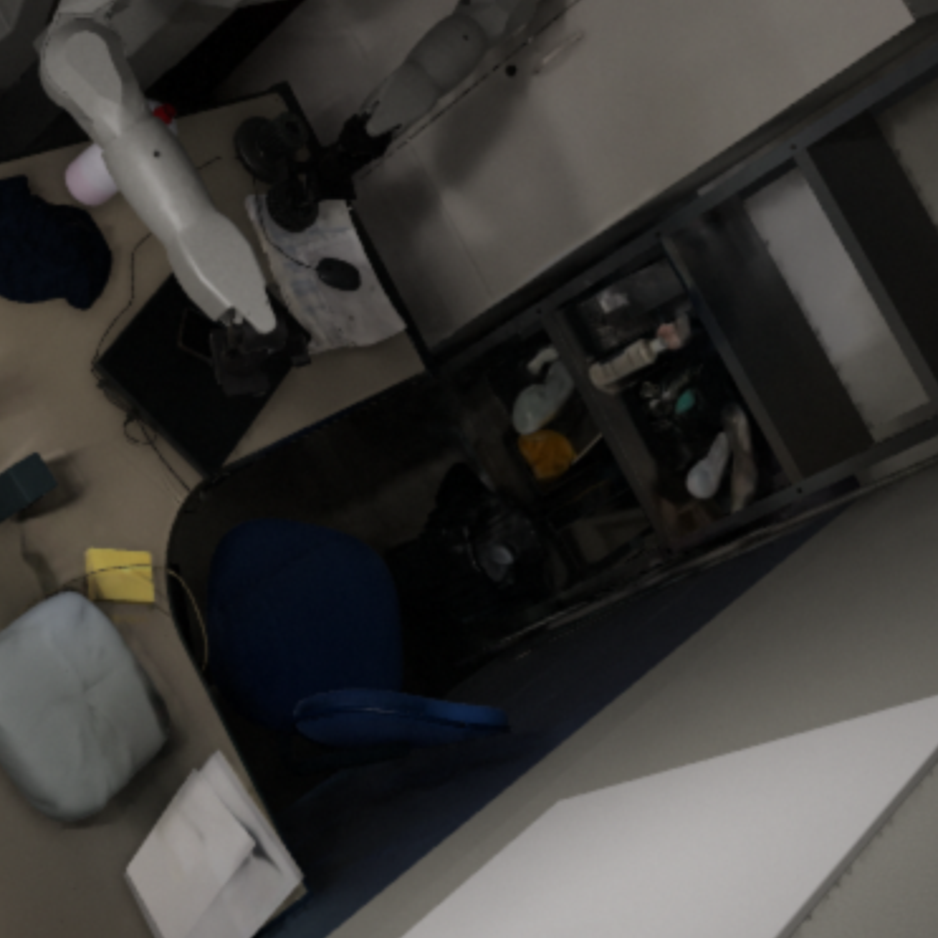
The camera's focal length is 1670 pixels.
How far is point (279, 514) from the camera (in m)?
3.68
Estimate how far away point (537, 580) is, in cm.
365.3
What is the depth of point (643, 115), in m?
3.21
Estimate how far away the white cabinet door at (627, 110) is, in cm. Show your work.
Actual size ≈ 40.0 cm
Edge pixels: (563, 15), (677, 184)
Size in the image = sqrt((677 - 563)^2 + (184 - 15)^2) = 204 px
Depth = focal length * actual size / size in the image = 1670 * 40.0 / 204 = 327.5 cm
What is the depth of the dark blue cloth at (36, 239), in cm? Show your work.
Actual size ≈ 17.0 cm
Edge pixels: (29, 302), (42, 197)
Size in the image = sqrt((42 - 29)^2 + (302 - 197)^2) = 106 px
Depth = focal length * actual size / size in the image = 1670 * 17.0 / 106 = 267.8 cm
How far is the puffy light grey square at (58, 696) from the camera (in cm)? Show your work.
Actual size ≈ 26.4 cm
Edge pixels: (9, 627), (122, 786)
Size in the image = sqrt((122 - 9)^2 + (786 - 627)^2) = 195 px
Depth = focal length * actual size / size in the image = 1670 * 26.4 / 195 = 226.1 cm
